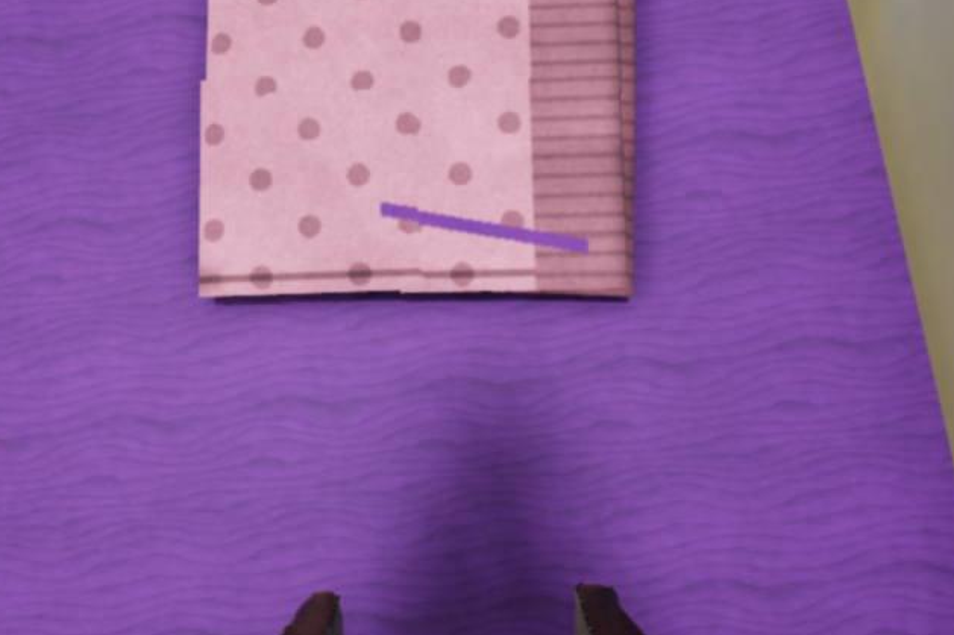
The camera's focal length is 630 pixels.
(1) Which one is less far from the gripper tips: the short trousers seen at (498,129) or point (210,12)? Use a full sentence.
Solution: Relative to the fingertips, the closer of the short trousers seen at (498,129) and point (210,12) is the short trousers seen at (498,129).
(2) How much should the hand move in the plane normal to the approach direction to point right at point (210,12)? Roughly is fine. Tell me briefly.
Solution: Shift 0.09 m to the left and 0.08 m up.
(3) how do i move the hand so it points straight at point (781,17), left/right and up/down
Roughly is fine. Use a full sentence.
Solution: In the plane at right angles to the fingers, the tool must move to align with point (781,17) by 0.13 m to the right and 0.08 m up.
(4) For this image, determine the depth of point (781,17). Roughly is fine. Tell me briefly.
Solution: The camera depth at point (781,17) is 0.24 m.
